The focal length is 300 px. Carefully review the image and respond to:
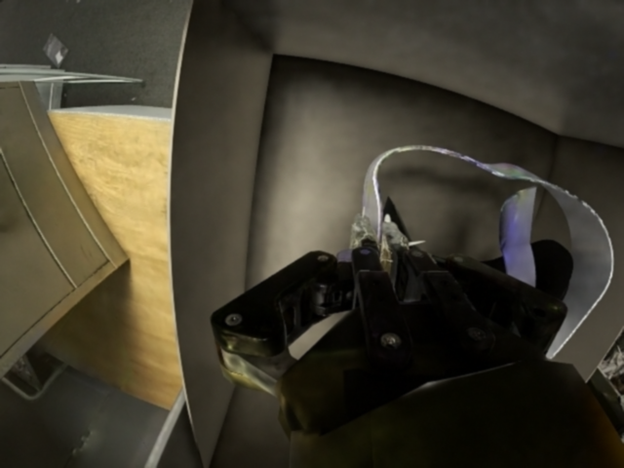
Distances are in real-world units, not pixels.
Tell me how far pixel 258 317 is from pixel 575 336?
31.0 centimetres

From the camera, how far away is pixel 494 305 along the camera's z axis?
0.360 ft

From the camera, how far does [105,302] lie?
0.476 metres

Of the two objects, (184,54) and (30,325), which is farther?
(30,325)

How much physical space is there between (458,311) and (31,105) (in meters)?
0.601

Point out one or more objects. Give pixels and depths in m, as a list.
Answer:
- white curved band (554, 265): 0.188 m
- plastic packet (58, 56): 1.056 m

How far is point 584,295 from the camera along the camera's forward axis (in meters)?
0.166

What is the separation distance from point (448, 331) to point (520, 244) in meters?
0.140

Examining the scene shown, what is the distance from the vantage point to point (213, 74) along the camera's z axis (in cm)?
14.6

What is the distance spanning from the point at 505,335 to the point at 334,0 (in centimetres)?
15.5

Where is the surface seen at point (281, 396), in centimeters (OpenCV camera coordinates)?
(-0.8, 4.0, 6.7)

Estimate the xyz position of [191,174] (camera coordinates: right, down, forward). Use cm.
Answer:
(-6.5, -3.2, 15.3)

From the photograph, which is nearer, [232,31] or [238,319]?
[238,319]

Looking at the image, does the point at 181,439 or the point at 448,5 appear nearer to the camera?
the point at 448,5

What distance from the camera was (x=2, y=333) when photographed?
187 mm

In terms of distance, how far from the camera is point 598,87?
0.094 m

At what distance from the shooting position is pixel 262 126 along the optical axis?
29.4 cm

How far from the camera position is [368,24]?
0.459 ft
